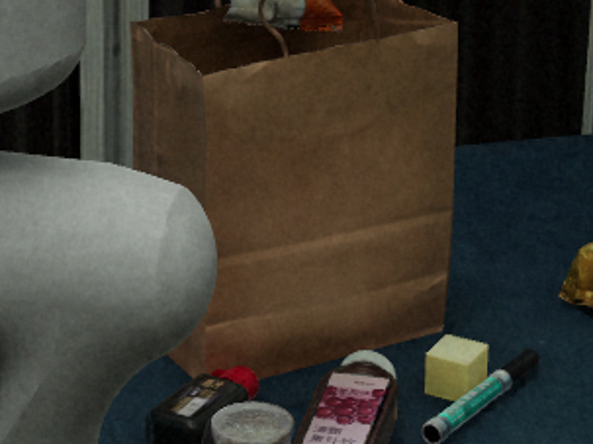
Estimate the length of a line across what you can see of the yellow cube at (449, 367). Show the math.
Actual span ≈ 4.6 cm
Edges: (424, 367), (486, 367)
Span in pixels = 486 - 424 = 62 px
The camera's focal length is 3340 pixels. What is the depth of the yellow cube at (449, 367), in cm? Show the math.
Distance from the camera = focal length × actual span / span in pixels = 3340 × 4.6 / 62 = 247.8 cm
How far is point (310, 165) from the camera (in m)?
2.397
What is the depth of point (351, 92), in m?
2.384
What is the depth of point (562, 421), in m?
2.405
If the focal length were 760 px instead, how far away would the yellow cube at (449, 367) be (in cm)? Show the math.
Distance from the camera = focal length × actual span / span in pixels = 760 × 4.6 / 62 = 56.4 cm
